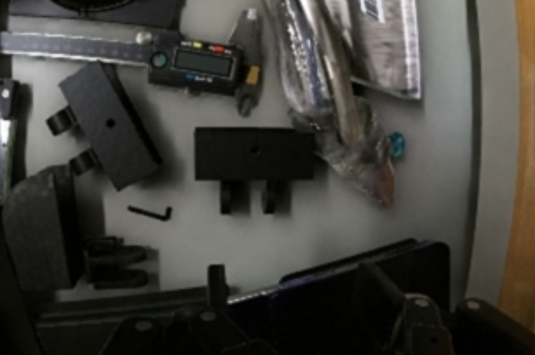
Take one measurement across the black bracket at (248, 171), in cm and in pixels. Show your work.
Physical span: about 7.5 cm
Endpoints: (195, 171), (313, 171)
Span in pixels = 313 - 195 = 118 px
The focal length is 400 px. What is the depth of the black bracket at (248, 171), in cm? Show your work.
Distance = focal length * physical span / span in pixels = 400 * 7.5 / 118 = 25.4 cm
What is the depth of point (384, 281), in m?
0.145
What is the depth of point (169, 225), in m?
0.287
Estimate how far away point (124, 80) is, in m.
0.254
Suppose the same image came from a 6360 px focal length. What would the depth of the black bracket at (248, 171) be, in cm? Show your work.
Distance = focal length * physical span / span in pixels = 6360 * 7.5 / 118 = 404.2 cm
